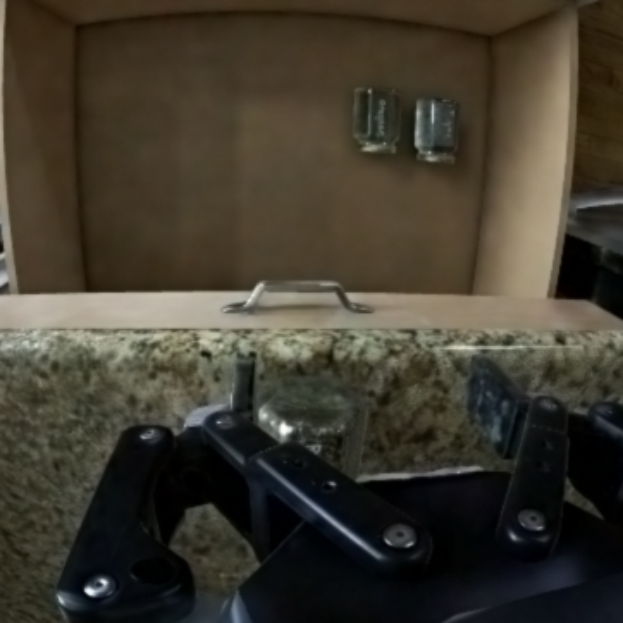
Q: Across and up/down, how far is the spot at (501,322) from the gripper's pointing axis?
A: 6.5 inches to the right; 2.0 inches down
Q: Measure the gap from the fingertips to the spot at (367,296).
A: around 10.6 inches
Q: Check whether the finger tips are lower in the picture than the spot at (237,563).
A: no
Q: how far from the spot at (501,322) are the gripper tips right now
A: around 10.2 inches
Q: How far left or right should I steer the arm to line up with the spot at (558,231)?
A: 11.9 inches to the right
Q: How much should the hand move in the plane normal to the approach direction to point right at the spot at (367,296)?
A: 2.2 inches to the right; 1.9 inches down
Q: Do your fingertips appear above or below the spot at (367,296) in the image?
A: below
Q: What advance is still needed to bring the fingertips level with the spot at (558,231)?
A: around 12.8 inches
